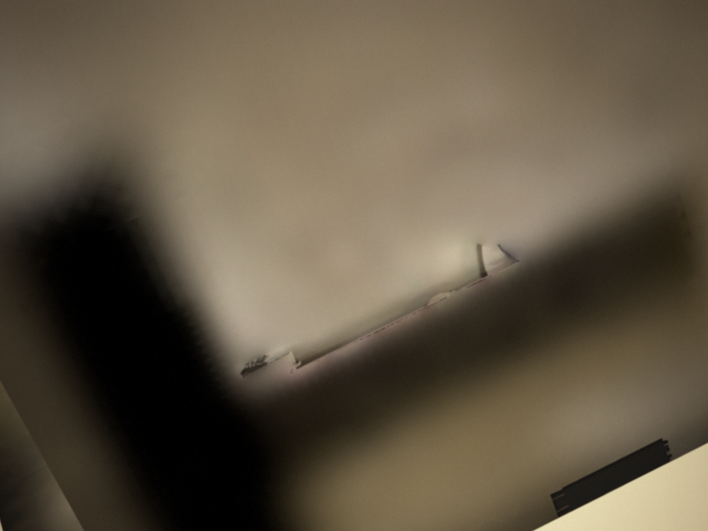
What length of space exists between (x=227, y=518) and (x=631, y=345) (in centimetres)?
96.4

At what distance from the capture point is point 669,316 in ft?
13.69

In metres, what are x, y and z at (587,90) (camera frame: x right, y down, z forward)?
(0.474, -0.354, 3.830)

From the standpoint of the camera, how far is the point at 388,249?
385.4 cm

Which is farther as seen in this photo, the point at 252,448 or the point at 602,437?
the point at 602,437

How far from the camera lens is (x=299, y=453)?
4022mm

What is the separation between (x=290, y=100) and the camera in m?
3.63

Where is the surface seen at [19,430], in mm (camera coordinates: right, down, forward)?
(-942, 463, 5320)

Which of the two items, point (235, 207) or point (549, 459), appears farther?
point (549, 459)

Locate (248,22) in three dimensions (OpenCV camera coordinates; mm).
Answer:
(-197, -452, 3523)

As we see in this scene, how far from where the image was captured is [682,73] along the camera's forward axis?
3.88 m

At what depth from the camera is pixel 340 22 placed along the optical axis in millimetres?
3583

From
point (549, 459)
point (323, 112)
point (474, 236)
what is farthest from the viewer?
point (549, 459)

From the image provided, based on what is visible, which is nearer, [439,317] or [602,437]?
[439,317]

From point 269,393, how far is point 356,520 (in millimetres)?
415

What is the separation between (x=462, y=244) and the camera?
3.91 metres

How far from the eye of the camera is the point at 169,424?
388.3 centimetres

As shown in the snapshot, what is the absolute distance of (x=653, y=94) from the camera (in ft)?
12.75

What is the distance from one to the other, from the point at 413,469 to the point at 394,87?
91.5cm

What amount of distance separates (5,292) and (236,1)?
71.4 cm

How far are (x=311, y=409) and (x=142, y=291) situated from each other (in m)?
0.49

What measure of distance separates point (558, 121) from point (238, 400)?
871mm

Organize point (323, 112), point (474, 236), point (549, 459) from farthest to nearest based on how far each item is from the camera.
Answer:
point (549, 459) > point (474, 236) > point (323, 112)
